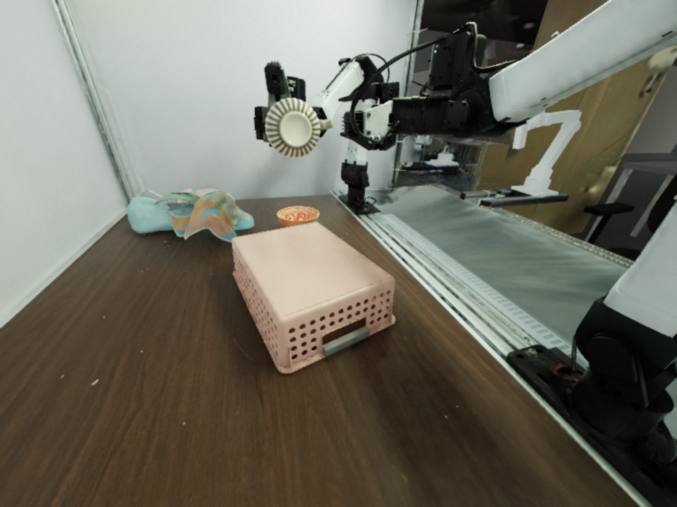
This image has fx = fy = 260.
Along the camera's viewing axis, the blue spotted orange towel at (210, 209) is 62.0 cm out.
Along the camera's viewing axis, the pink plastic basket at (310, 288) is 37.6 cm out.
Along the camera's viewing axis, the surface at (242, 388) is 32.8 cm out.
Along the camera's viewing axis, the grey striped mug at (293, 126) is 45.8 cm out.
Along the camera's viewing axis, the surface at (368, 447) is 27.5 cm out.
Along the camera's viewing axis, the surface at (329, 105) is 68.7 cm out.
Relative to the camera, the surface at (67, 265) sits at a depth of 59.0 cm.
